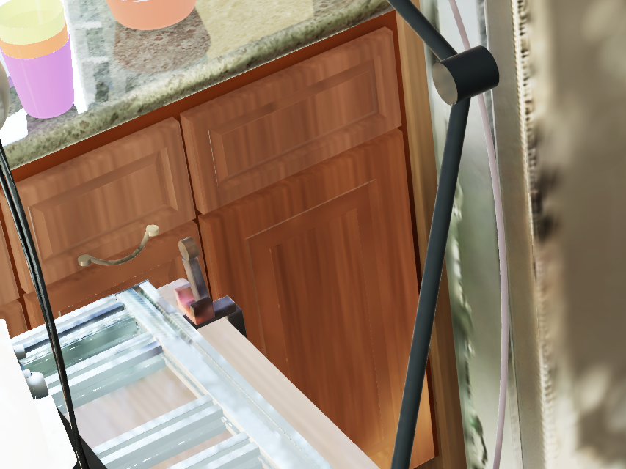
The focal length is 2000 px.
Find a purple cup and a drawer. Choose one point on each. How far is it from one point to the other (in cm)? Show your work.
Purple cup: at (45, 83), depth ≈ 217.1 cm
Drawer: at (224, 140), depth ≈ 235.4 cm
Difference in the image plane ≈ 18.9 cm
Depth difference = 235.4 - 217.1 = 18.3 cm
Total distance = √(difference in the image plane² + depth difference²) = √(18.9² + 18.3²) = 26.3 cm
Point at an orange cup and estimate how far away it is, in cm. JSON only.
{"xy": [17, 50], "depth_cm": 214.3}
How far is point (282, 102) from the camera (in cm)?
238.4
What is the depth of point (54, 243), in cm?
228.1
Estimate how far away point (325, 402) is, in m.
2.658
